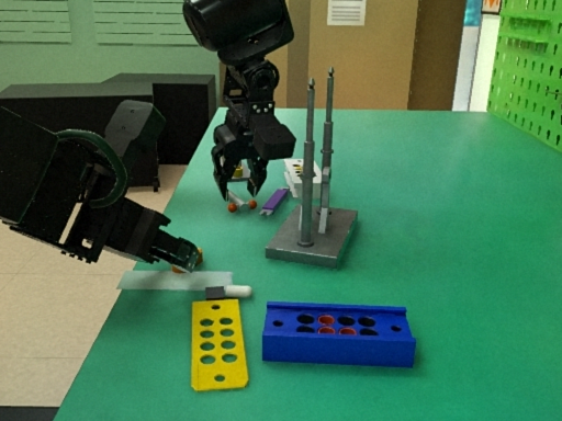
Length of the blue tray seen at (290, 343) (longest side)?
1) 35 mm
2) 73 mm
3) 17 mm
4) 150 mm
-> 4
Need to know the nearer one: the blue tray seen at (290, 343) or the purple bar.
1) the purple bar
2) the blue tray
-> 2
